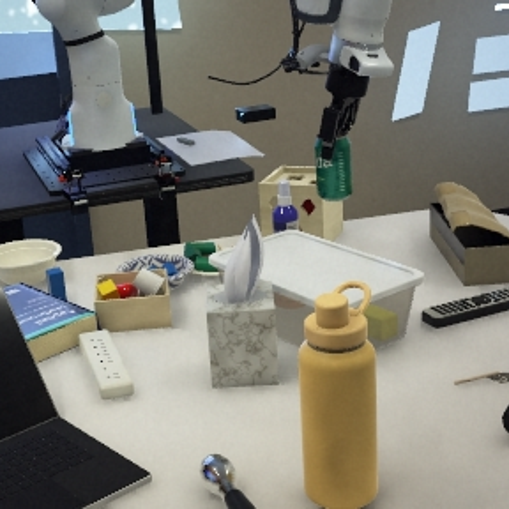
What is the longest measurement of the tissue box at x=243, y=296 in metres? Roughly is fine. 0.2 metres
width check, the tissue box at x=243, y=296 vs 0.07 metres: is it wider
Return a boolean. True
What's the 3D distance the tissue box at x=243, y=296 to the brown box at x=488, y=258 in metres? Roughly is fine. 0.5 metres
